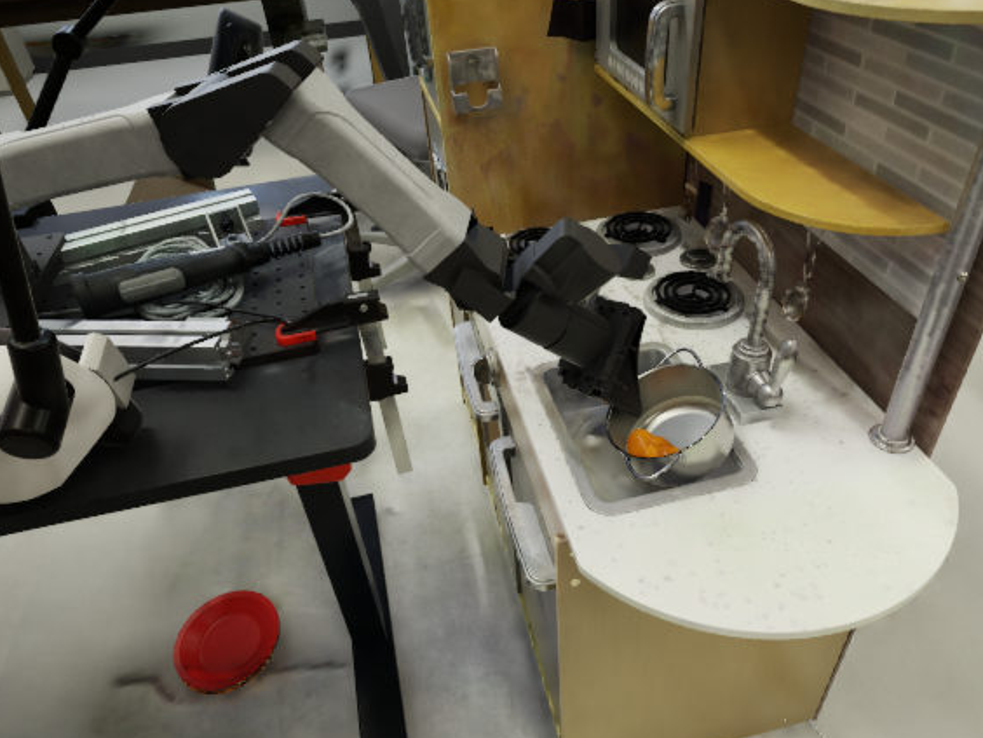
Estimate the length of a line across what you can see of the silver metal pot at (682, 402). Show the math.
True span ≈ 12.4 cm
Opposite edges: (626, 460), (722, 389)
Span in the image = sqrt((722 - 626)^2 + (460 - 389)^2) = 119 px
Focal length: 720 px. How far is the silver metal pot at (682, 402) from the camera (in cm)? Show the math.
Distance = focal length * true span / span in the image = 720 * 12.4 / 119 = 75.0 cm
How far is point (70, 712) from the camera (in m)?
1.182
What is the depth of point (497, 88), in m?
1.011
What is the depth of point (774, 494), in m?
0.712
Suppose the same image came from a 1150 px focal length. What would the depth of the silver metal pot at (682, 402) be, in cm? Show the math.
Distance = focal length * true span / span in the image = 1150 * 12.4 / 119 = 119.8 cm
